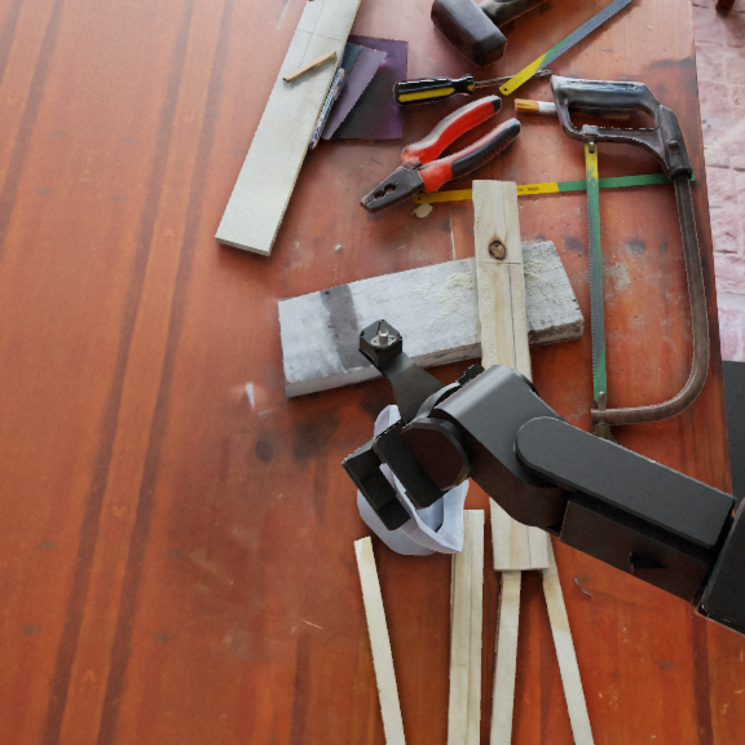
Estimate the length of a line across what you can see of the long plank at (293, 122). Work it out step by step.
Actual size: about 5.8 cm
Opposite edges: (264, 112), (314, 130)
Size in pixels = sqrt((314 - 264)^2 + (130 - 112)^2) = 53 px
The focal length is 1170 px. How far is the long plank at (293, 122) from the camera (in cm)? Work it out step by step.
Distance = focal length * actual size / size in pixels = 1170 * 5.8 / 53 = 128.0 cm
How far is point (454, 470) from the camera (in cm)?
83.3
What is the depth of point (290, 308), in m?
1.116
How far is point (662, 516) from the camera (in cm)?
75.8
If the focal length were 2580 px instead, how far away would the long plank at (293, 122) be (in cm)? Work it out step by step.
Distance = focal length * actual size / size in pixels = 2580 * 5.8 / 53 = 282.3 cm
